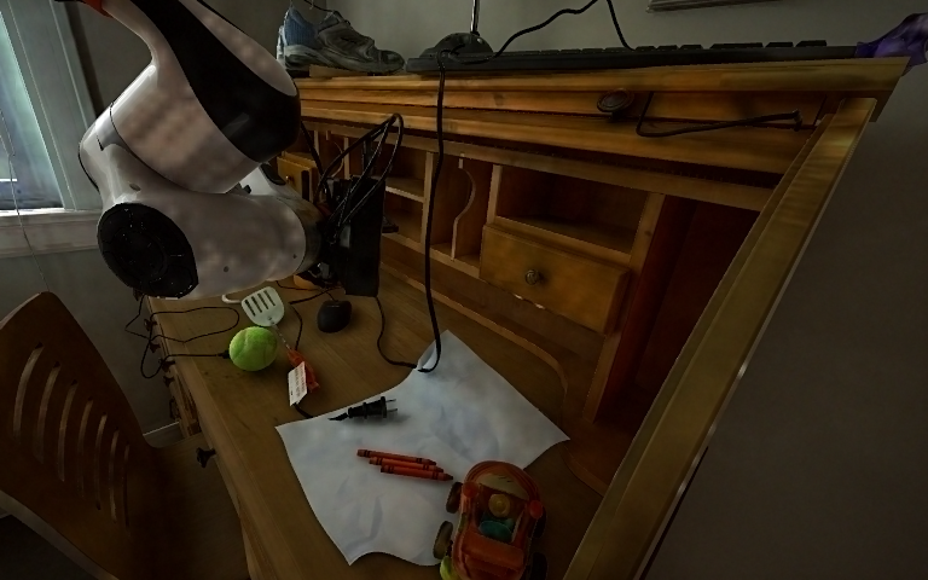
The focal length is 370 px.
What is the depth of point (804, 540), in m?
0.54
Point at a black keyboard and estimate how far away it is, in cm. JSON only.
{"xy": [806, 50], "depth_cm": 26.3}
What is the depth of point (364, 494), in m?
0.38
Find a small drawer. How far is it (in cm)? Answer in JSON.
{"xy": [592, 283], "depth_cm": 42.4}
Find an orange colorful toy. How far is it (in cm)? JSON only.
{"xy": [493, 525], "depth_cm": 30.8}
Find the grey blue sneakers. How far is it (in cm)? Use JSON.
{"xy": [307, 50], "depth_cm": 73.0}
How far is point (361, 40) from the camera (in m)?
0.78
